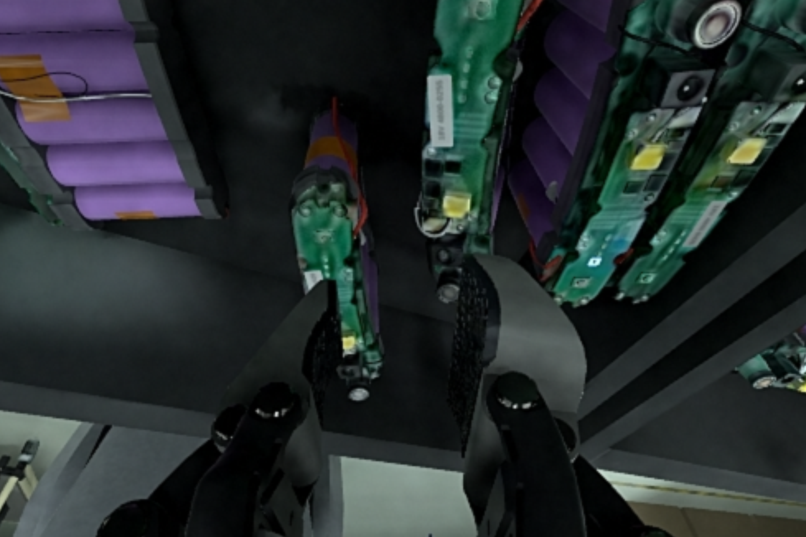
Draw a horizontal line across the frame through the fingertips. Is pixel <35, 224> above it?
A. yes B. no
A.
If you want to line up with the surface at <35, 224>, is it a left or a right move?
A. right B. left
B.
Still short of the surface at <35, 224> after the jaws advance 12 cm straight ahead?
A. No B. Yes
A.
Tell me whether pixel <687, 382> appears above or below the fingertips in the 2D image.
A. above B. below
B.
